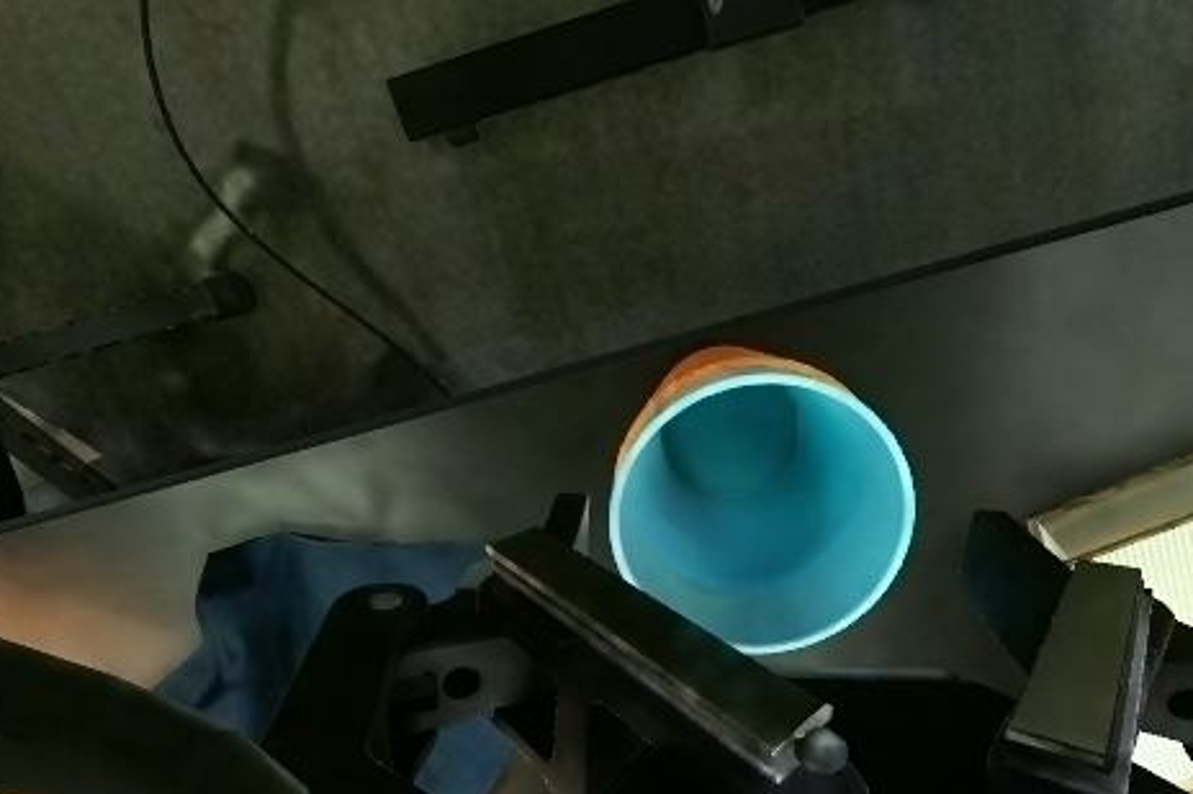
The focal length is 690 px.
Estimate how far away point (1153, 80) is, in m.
0.908
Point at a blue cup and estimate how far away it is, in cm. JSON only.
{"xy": [718, 540], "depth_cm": 23.2}
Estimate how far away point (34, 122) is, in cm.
87.8
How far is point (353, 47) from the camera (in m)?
0.864
